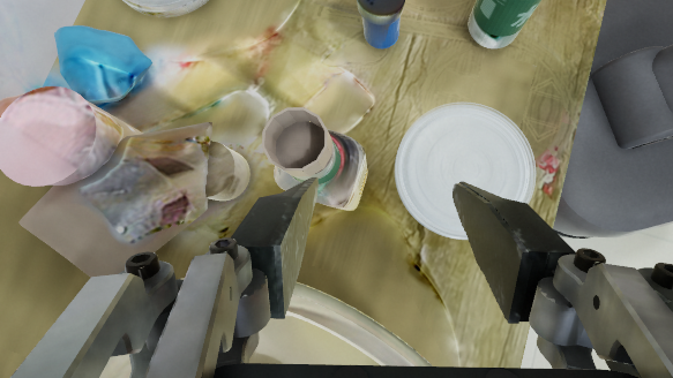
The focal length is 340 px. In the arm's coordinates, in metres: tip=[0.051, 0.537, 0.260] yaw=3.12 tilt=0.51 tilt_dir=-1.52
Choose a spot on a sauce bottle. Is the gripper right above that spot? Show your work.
Sauce bottle: at (306, 141)
Going straight down, the gripper lands at: (379, 213)
Offset right in the image ≈ -0.046 m
Offset up in the image ≈ 0.033 m
Image right, in the arm's axes = (cos(yaw), sin(yaw)) = (cos(3.12), sin(3.12)) = (-1.000, 0.022)
Image up, in the arm's axes = (-sin(yaw), cos(yaw)) = (-0.022, -1.000)
Move = offset right × image right + offset up × image up = -0.046 × (-1.000, 0.022) + 0.033 × (-0.022, -1.000) = (0.045, -0.034) m
Goal = tip + move = (0.051, 0.537) + (0.045, -0.034) = (0.096, 0.503) m
Distance to move = √(0.045² + (-0.034)²) = 0.056 m
Lined up (within 0.02 m)? 0.056 ≥ 0.02, so no
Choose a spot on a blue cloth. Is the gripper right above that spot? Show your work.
Blue cloth: at (121, 62)
Going straight down, the gripper lands at: (379, 213)
Offset right in the image ≈ -0.275 m
Offset up in the image ≈ 0.149 m
Image right, in the arm's axes = (cos(yaw), sin(yaw)) = (cos(3.12), sin(3.12)) = (-1.000, 0.022)
Image up, in the arm's axes = (-sin(yaw), cos(yaw)) = (-0.022, -1.000)
Move = offset right × image right + offset up × image up = -0.275 × (-1.000, 0.022) + 0.149 × (-0.022, -1.000) = (0.272, -0.155) m
Goal = tip + move = (0.051, 0.537) + (0.272, -0.155) = (0.323, 0.382) m
Distance to move = √(0.272² + (-0.155)²) = 0.313 m
Lined up (within 0.02 m)? 0.313 ≥ 0.02, so no
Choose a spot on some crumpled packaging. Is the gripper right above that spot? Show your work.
Crumpled packaging: at (134, 189)
Going straight down, the gripper lands at: (379, 213)
Offset right in the image ≈ -0.219 m
Offset up in the image ≈ 0.012 m
Image right, in the arm's axes = (cos(yaw), sin(yaw)) = (cos(3.12), sin(3.12)) = (-1.000, 0.022)
Image up, in the arm's axes = (-sin(yaw), cos(yaw)) = (-0.022, -1.000)
Move = offset right × image right + offset up × image up = -0.219 × (-1.000, 0.022) + 0.012 × (-0.022, -1.000) = (0.219, -0.017) m
Goal = tip + move = (0.051, 0.537) + (0.219, -0.017) = (0.270, 0.520) m
Distance to move = √(0.219² + (-0.017)²) = 0.220 m
Lined up (within 0.02 m)? 0.220 ≥ 0.02, so no
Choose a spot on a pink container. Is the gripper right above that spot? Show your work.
Pink container: at (42, 123)
Going straight down, the gripper lands at: (379, 213)
Offset right in the image ≈ -0.283 m
Offset up in the image ≈ 0.063 m
Image right, in the arm's axes = (cos(yaw), sin(yaw)) = (cos(3.12), sin(3.12)) = (-1.000, 0.022)
Image up, in the arm's axes = (-sin(yaw), cos(yaw)) = (-0.022, -1.000)
Move = offset right × image right + offset up × image up = -0.283 × (-1.000, 0.022) + 0.063 × (-0.022, -1.000) = (0.282, -0.069) m
Goal = tip + move = (0.051, 0.537) + (0.282, -0.069) = (0.333, 0.468) m
Distance to move = √(0.282² + (-0.069)²) = 0.290 m
Lined up (within 0.02 m)? 0.290 ≥ 0.02, so no
